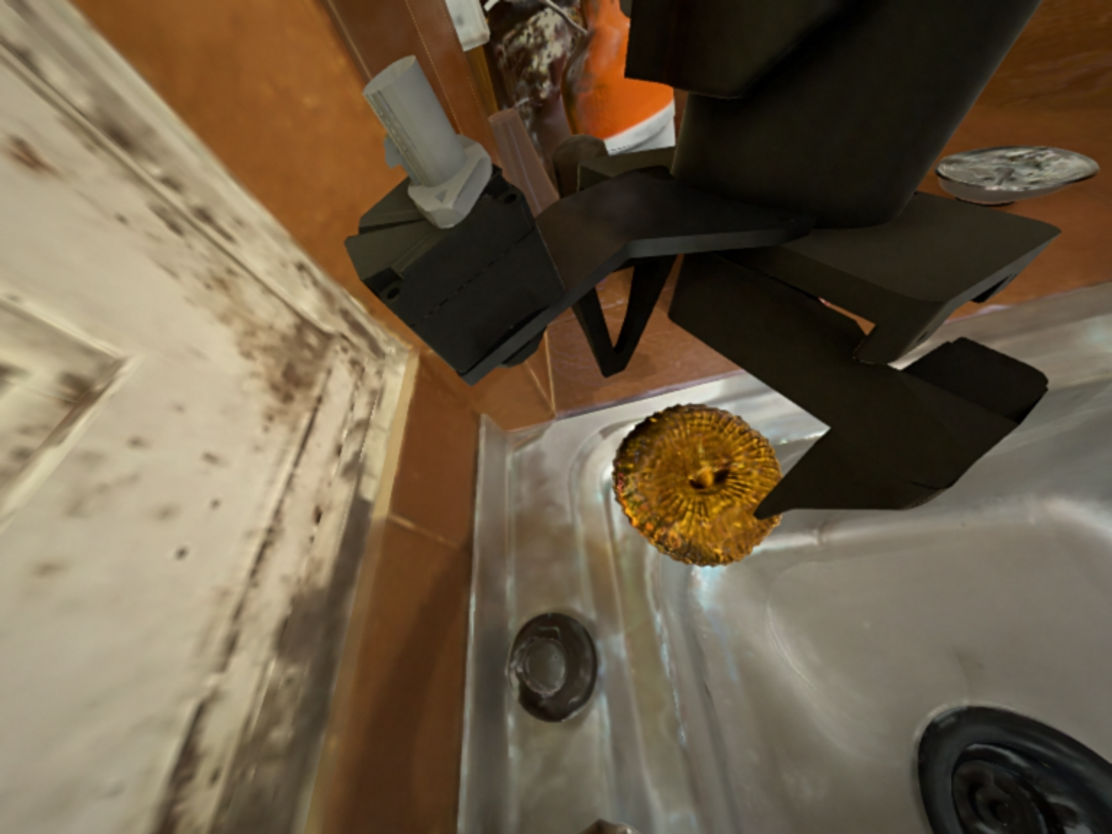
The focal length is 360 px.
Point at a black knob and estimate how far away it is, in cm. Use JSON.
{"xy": [548, 676], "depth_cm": 16.5}
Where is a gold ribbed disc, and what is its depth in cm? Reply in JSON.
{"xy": [692, 469], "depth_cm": 19.9}
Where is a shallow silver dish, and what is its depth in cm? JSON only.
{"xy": [1025, 175], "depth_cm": 24.2}
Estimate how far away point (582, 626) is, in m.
0.185
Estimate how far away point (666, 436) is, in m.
0.198
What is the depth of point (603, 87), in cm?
32.6
